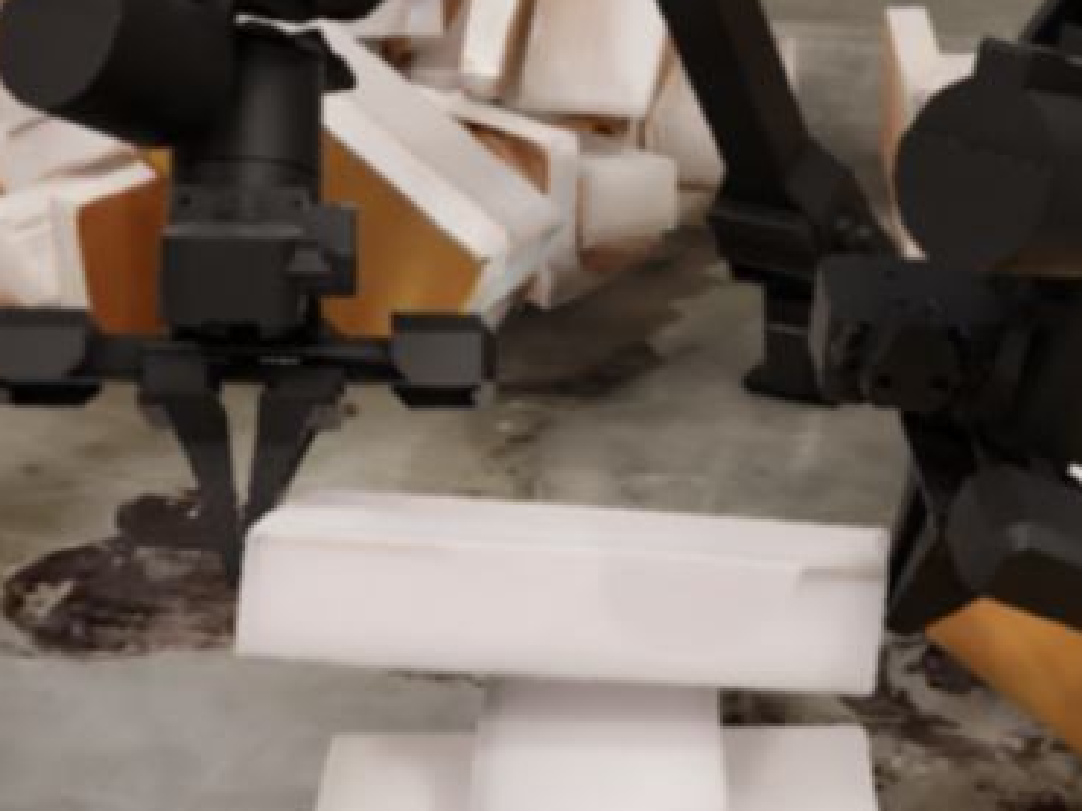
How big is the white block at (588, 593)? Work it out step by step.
Physical span ≈ 22.7 cm
Edges: (242, 572), (883, 612)
Apparent span = √((883 - 242)² + (612 - 572)²) = 642 px
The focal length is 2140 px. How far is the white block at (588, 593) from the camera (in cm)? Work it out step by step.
Distance from the camera = focal length · physical span / apparent span = 2140 · 22.7 / 642 = 75.7 cm
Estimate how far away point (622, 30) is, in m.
1.41
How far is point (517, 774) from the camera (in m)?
0.77
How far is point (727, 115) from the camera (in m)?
1.13
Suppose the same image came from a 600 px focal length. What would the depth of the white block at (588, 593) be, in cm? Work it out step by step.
Distance from the camera = focal length · physical span / apparent span = 600 · 22.7 / 642 = 21.2 cm
